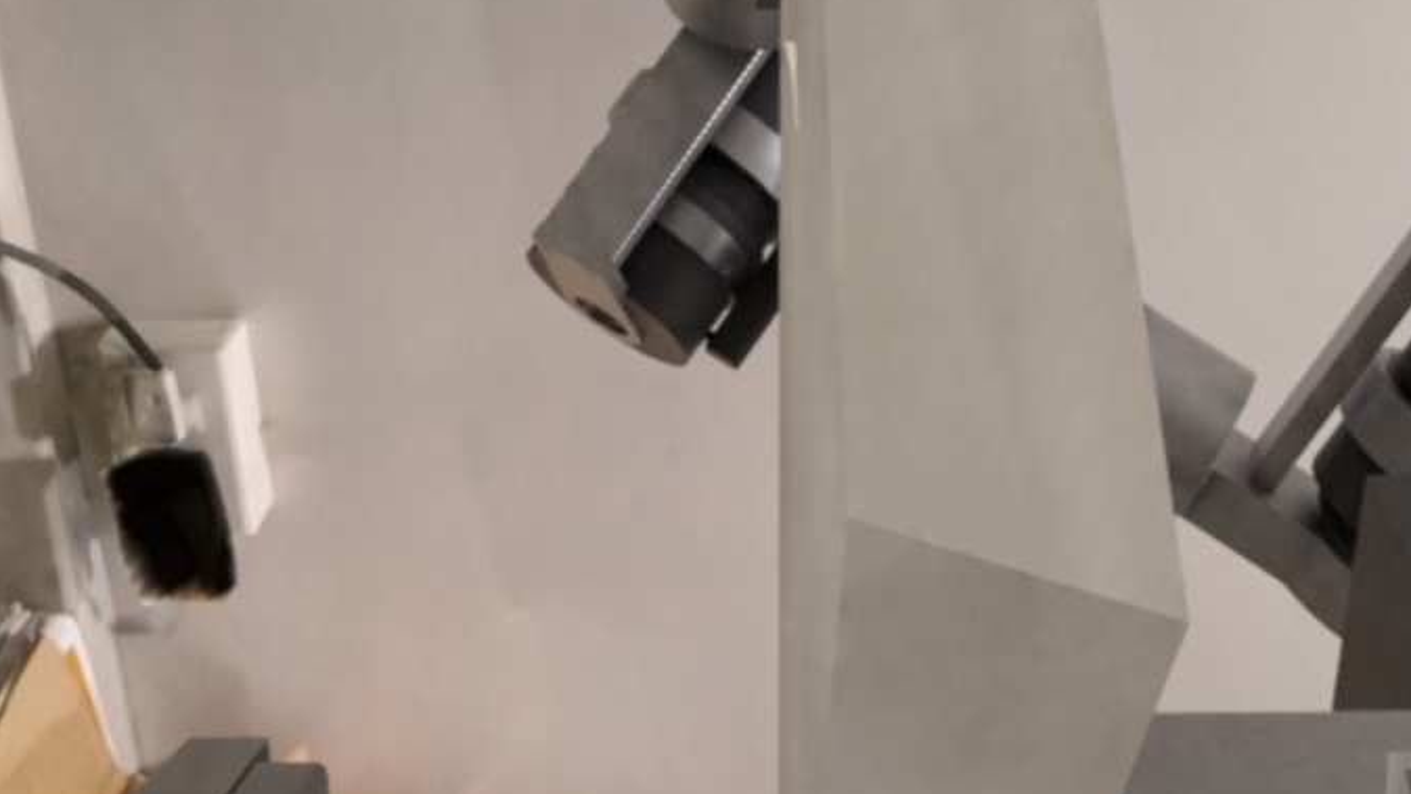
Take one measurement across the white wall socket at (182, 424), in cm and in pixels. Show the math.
True span ≈ 15.9 cm
Edges: (175, 320), (194, 601)
Apparent span = √((194 - 175)² + (601 - 320)²) = 282 px
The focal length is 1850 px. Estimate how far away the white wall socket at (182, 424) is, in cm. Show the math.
Distance = focal length · true span / apparent span = 1850 · 15.9 / 282 = 104.3 cm
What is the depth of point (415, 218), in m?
1.03
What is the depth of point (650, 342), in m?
0.70
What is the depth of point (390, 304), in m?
1.06
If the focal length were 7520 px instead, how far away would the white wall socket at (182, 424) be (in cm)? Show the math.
Distance = focal length · true span / apparent span = 7520 · 15.9 / 282 = 424.0 cm
